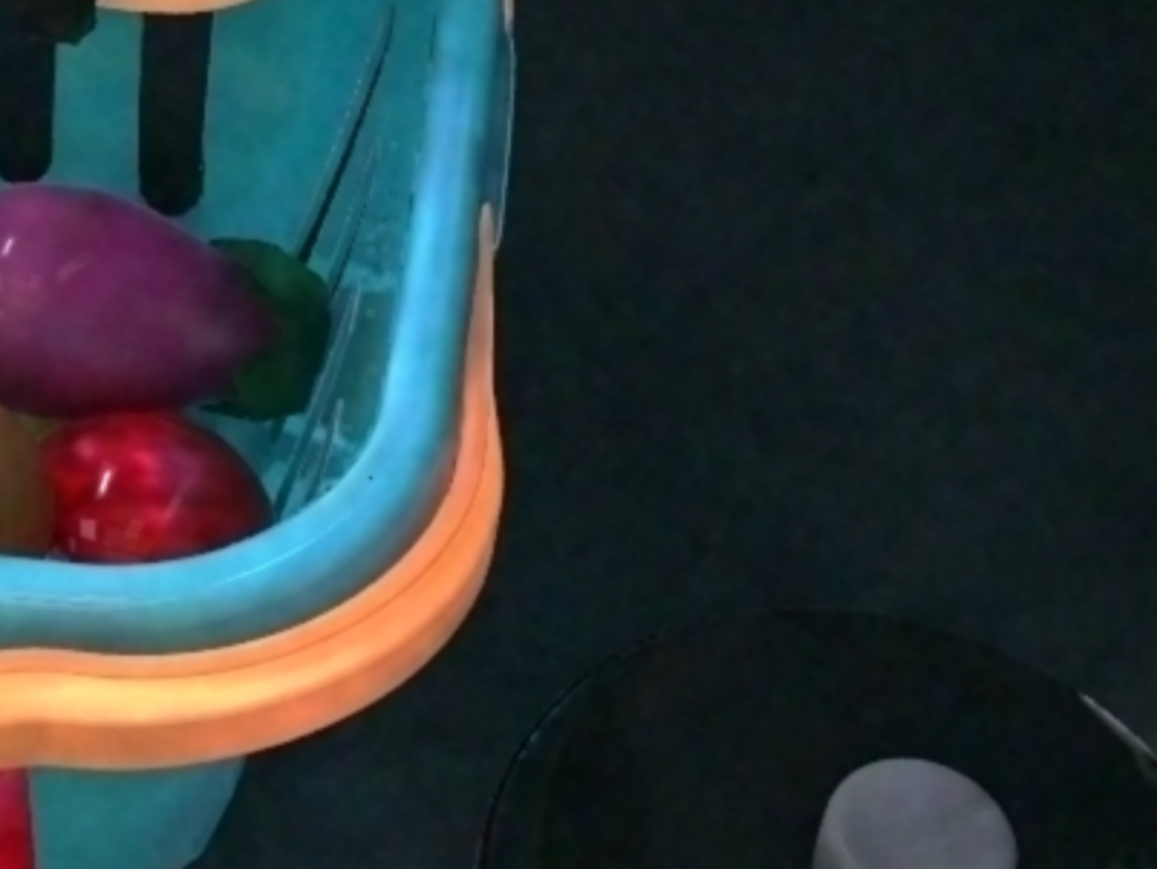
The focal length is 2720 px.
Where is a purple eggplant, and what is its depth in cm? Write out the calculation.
Location: (183, 319)
Endpoints: (105, 412), (135, 202)
Size in the image = sqrt((135 - 105)^2 + (412 - 202)^2) = 212 px
Physical size: about 3.6 cm
Distance from the camera = focal length * physical size / size in the image = 2720 * 3.6 / 212 = 46.2 cm
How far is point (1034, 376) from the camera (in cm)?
56.5
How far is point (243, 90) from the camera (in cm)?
53.7
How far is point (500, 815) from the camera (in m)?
0.386
